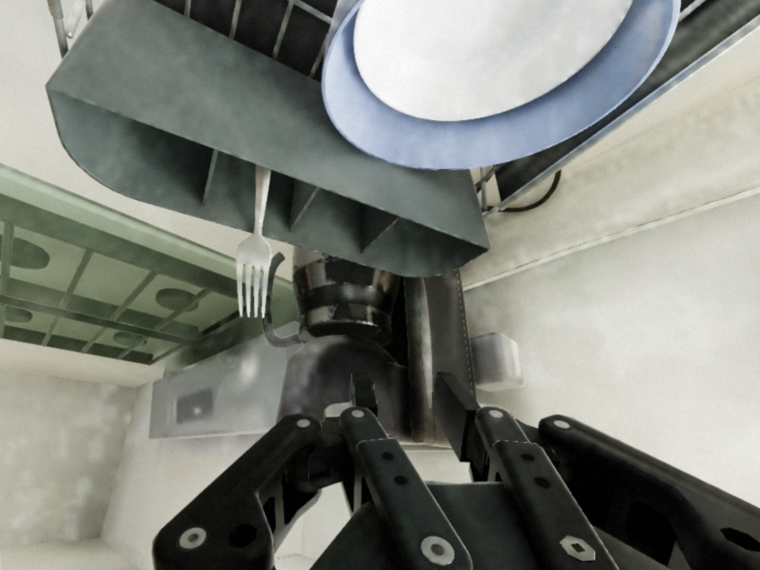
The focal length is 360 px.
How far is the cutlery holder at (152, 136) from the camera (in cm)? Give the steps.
True size ~ 31.8 cm
Opposite edges: (61, 60), (470, 261)
Size in pixels = sqrt((470 - 61)**2 + (261 - 60)**2) = 456 px
Depth = focal length * true size / size in pixels = 360 * 31.8 / 456 = 25.1 cm
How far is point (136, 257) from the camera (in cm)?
55.5
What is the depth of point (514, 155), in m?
0.26
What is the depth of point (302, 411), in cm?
32.0
